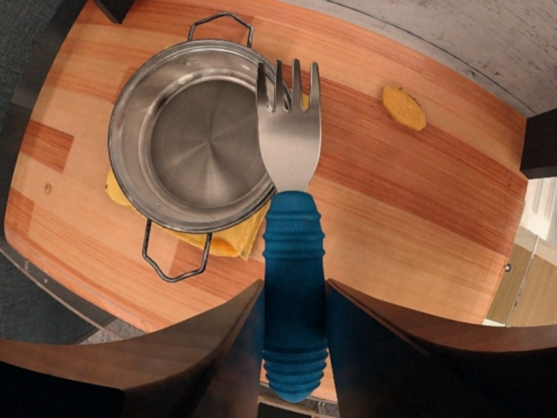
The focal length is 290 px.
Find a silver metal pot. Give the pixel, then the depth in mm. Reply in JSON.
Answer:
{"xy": [198, 109], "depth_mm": 159}

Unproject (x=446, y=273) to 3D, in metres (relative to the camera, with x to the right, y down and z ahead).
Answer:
(0.111, 0.042, 0.166)

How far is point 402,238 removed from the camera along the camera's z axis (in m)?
0.17

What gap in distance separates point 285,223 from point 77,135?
0.590ft

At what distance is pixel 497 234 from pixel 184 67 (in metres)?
0.23

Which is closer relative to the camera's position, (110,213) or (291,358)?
(291,358)

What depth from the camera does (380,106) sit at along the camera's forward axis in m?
0.17

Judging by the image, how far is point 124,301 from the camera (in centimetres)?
17.2

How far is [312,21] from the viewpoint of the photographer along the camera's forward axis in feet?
0.54

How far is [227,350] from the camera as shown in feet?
0.12

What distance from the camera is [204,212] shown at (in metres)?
0.16

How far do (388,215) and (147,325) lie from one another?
173mm

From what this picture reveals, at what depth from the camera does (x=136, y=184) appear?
5.51 inches

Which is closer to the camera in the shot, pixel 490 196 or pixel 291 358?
pixel 291 358

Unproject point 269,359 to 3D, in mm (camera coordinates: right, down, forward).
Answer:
(-3, 53, 92)

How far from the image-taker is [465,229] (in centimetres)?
16.5

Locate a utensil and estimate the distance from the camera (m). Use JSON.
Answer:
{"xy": [289, 362], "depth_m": 0.090}

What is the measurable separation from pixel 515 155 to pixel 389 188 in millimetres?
114
